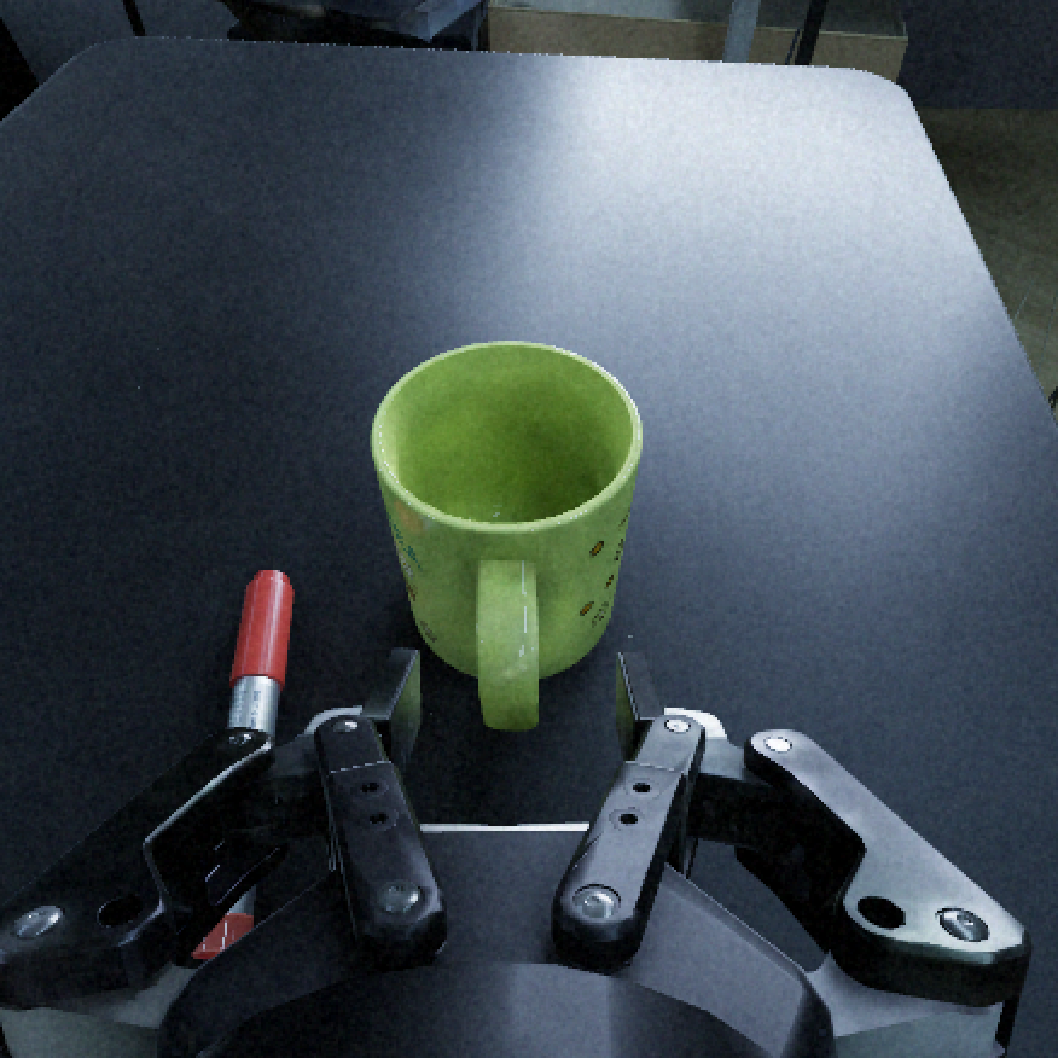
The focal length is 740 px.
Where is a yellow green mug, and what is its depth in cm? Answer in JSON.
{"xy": [527, 440], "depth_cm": 29.0}
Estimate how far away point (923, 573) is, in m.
0.32
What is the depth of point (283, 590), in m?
0.29
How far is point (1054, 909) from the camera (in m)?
0.24
